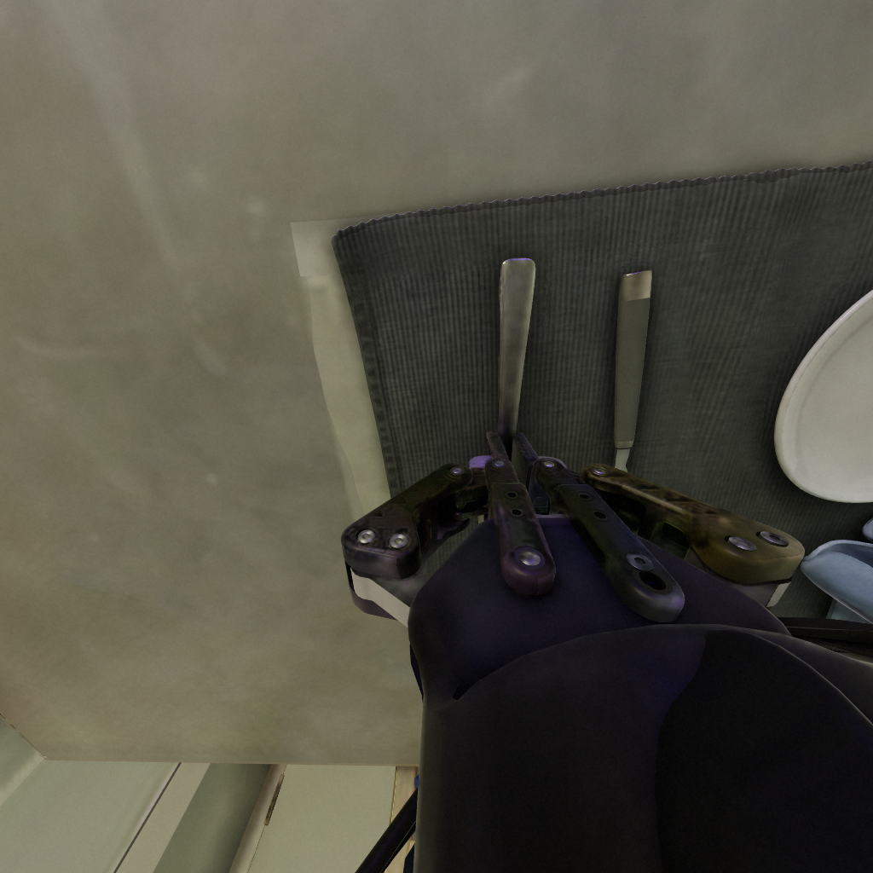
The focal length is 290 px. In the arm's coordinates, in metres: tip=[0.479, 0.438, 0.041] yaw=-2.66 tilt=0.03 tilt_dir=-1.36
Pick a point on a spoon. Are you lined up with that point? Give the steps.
Spoon: pixel (630, 379)
Spot straight below the gripper: (498, 437)
Error right in the picture ≈ 0.068 m
Error up in the picture ≈ 0.038 m
Picture right, in the arm's axes = (cos(yaw), sin(yaw)) = (cos(-2.66), sin(-2.66)) = (-0.886, -0.463)
Picture up, in the arm's axes = (-sin(yaw), cos(yaw)) = (0.463, -0.886)
Move = error right × picture right + error up × picture up = 0.068 × (-0.886, -0.463) + 0.038 × (0.463, -0.886) = (-0.043, -0.065) m
Target = tip + move = (0.479, 0.438) + (-0.043, -0.065) = (0.436, 0.373) m
Length of the move = √((-0.043)² + (-0.065)²) = 0.078 m
Lined up (within 0.02 m)? 0.078 ≥ 0.02, so no
